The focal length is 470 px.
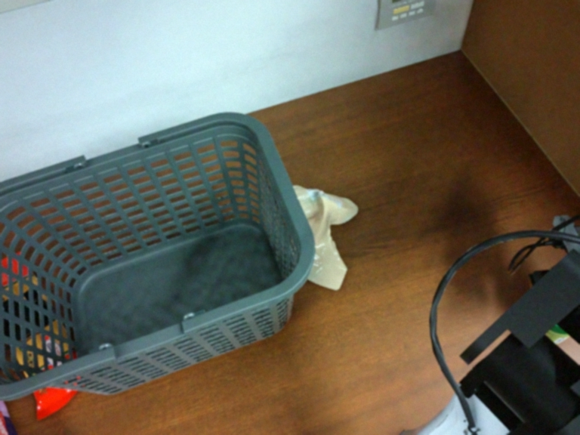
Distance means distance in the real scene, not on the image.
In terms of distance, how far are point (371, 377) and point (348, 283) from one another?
0.165 meters

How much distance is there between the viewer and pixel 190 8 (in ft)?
2.666

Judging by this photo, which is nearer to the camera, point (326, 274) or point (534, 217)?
point (326, 274)

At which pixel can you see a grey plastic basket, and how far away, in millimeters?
[116,340], 787 millimeters

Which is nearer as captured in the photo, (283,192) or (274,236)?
(283,192)

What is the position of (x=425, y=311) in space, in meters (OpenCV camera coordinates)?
(0.231, 0.161, 0.799)

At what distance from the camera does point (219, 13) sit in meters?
0.837

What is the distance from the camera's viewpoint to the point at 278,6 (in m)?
0.864

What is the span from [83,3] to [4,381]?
571 mm

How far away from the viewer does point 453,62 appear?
1094 millimetres

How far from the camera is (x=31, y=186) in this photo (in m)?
0.659

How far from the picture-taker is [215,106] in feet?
3.328

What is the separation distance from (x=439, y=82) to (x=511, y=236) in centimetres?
80.4

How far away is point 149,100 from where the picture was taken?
94.5 cm

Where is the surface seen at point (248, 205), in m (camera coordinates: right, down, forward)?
(-0.073, -0.021, 0.829)

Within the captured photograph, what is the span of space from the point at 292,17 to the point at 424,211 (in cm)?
44.9

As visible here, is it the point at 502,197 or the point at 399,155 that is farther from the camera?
the point at 399,155

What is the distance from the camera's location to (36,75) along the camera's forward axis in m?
0.823
